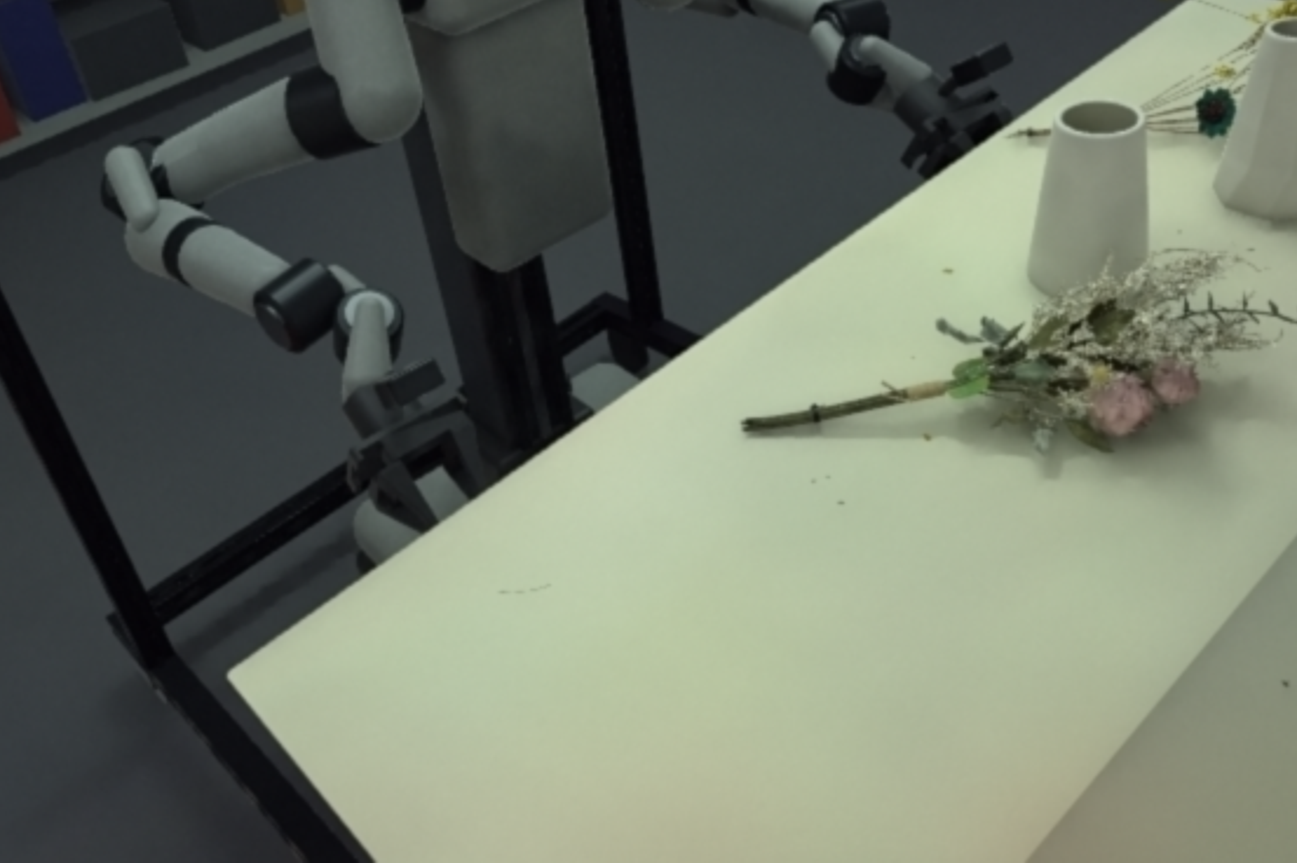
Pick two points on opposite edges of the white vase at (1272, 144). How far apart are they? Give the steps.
True size ≈ 14.2 cm
Edge pixels: (1272, 21), (1272, 218)
Apparent size = 218 - 21 = 197 px
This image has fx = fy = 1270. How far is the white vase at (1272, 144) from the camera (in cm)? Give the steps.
Distance = focal length × true size / apparent size = 1270 × 14.2 / 197 = 91.5 cm
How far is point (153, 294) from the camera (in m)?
2.721
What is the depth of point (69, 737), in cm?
175.2
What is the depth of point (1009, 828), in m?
0.588
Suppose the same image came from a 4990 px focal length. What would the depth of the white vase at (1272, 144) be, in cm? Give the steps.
Distance = focal length × true size / apparent size = 4990 × 14.2 / 197 = 359.7 cm
